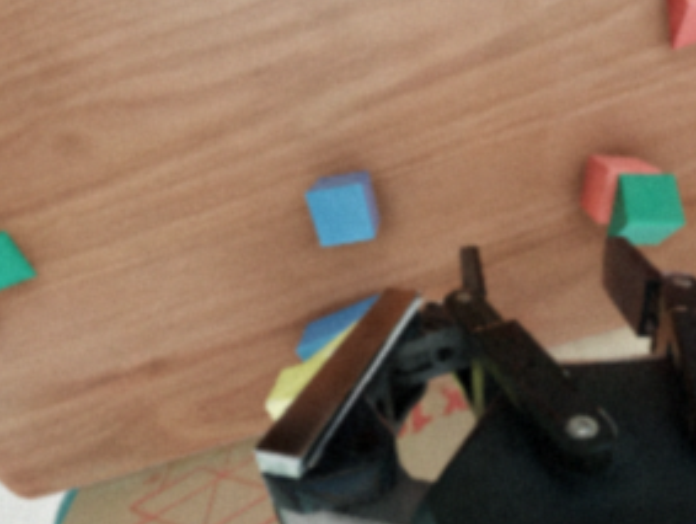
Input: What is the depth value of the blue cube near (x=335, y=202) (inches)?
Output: 8.9 in, roughly.
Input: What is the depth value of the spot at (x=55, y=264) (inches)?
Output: 12.1 in, roughly.
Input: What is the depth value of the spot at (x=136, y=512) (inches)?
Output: 14.9 in, roughly.
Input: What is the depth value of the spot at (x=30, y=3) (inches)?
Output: 9.6 in, roughly.
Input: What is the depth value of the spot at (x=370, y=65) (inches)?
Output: 8.8 in, roughly.
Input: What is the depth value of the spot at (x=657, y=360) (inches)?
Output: 3.3 in, roughly.
